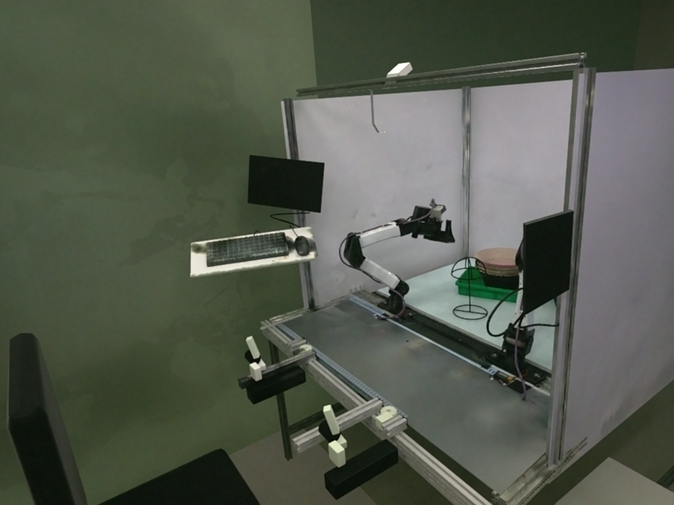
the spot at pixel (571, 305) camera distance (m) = 1.05
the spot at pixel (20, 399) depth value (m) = 0.94
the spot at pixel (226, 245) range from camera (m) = 1.89
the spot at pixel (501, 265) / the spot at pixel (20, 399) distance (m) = 1.76
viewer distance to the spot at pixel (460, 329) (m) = 1.88
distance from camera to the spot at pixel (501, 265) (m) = 2.03
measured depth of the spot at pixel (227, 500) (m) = 1.46
